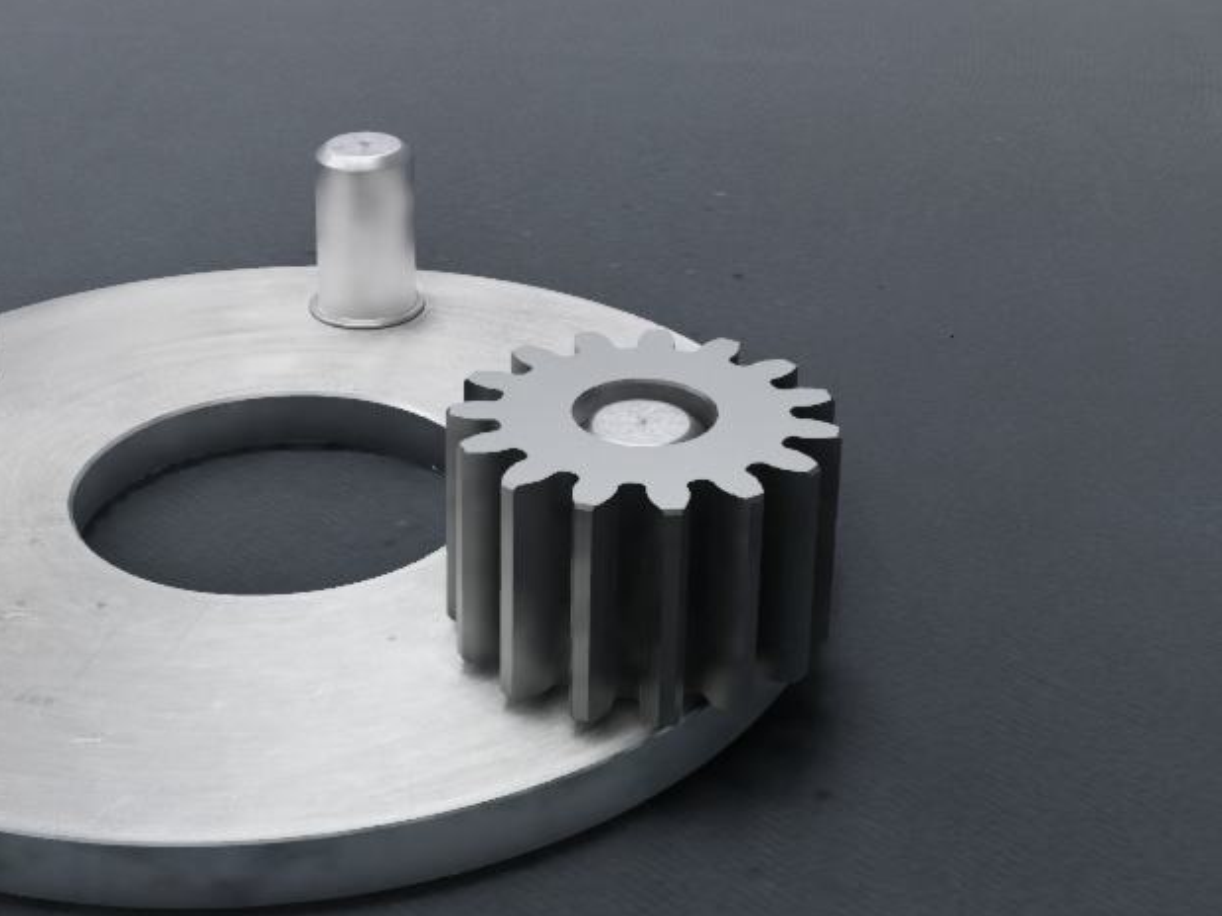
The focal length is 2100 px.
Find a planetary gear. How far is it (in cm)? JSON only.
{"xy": [611, 534], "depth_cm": 21.0}
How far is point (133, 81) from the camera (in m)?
0.431
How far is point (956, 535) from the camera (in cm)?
27.1
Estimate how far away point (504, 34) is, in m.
0.470
